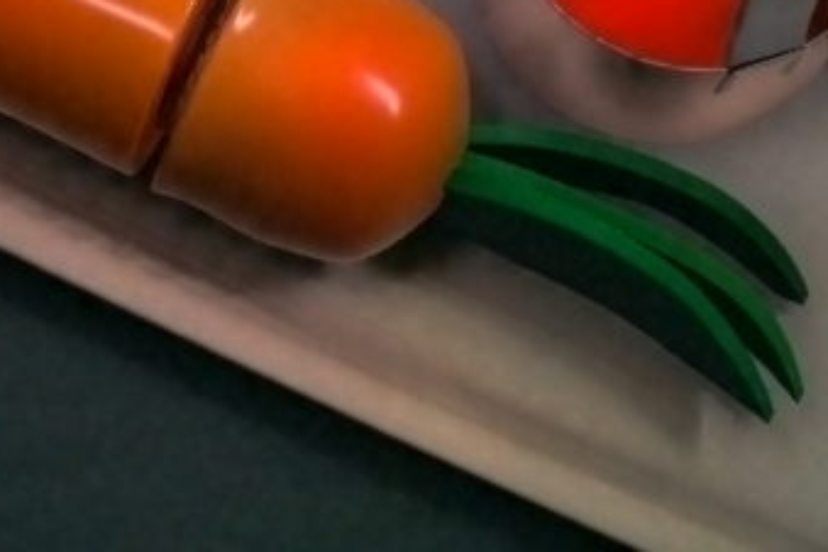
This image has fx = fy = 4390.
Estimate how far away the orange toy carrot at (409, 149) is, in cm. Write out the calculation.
Physical span ≈ 8.9 cm
Edges: (203, 53), (776, 320)
Span in the image = √((776 − 203)² + (320 − 53)²) = 632 px
Depth = focal length × physical span / span in the image = 4390 × 8.9 / 632 = 61.8 cm
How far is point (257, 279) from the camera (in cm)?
63.1
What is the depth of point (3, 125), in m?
0.64
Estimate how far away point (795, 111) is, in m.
0.64
